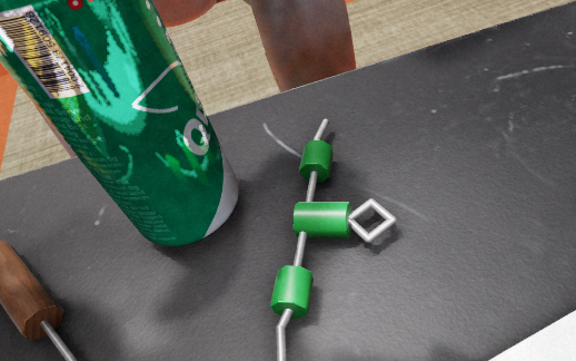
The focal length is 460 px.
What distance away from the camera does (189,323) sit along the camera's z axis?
7.67 inches

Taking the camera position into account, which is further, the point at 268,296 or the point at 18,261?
the point at 18,261

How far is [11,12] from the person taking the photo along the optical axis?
0.420ft

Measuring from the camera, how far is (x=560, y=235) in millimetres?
181

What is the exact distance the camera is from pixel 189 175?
7.40 inches

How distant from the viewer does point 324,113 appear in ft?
0.859

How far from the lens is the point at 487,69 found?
25.5 centimetres

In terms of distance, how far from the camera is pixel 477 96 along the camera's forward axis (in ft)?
0.798

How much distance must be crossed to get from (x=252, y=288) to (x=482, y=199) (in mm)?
107

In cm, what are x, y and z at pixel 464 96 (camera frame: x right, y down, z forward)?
(9.5, -4.5, 24.6)

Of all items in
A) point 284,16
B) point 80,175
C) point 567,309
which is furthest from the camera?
point 284,16

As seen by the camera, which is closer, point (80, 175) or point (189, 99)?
point (189, 99)

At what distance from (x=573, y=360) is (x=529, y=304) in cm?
2.8

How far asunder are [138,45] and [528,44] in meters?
0.221

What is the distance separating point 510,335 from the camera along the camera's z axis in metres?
0.161

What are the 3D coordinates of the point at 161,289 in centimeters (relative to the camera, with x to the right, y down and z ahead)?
(-5.6, 4.8, 20.9)

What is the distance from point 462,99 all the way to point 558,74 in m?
0.053
